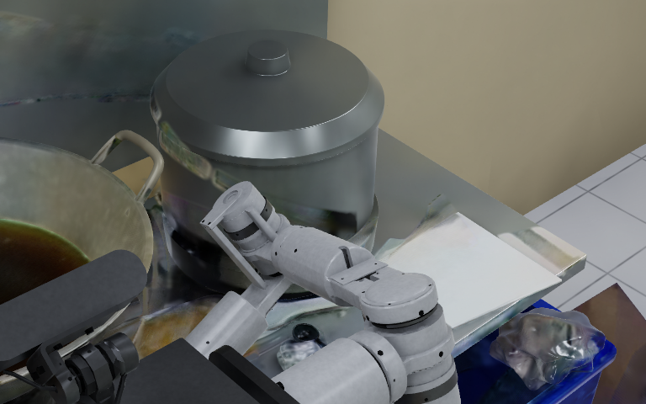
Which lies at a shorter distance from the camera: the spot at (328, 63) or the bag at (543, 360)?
spot at (328, 63)
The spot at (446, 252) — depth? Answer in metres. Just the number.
2.3
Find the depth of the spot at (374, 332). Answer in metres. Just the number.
1.3
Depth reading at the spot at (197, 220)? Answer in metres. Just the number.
2.1
